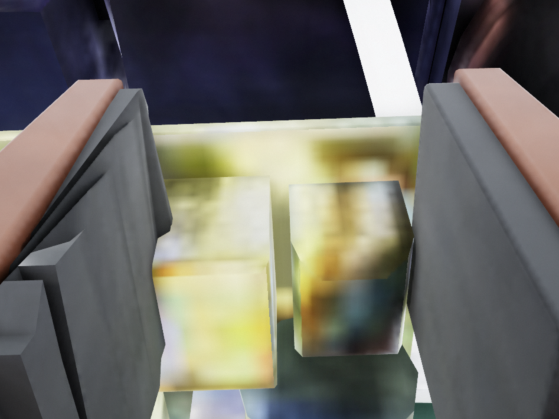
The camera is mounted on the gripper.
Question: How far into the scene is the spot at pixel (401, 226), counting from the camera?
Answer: 7 centimetres.

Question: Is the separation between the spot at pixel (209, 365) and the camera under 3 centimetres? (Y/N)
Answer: N.

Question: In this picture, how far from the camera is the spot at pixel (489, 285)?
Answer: 4 centimetres.

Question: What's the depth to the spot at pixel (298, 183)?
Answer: 7 centimetres.

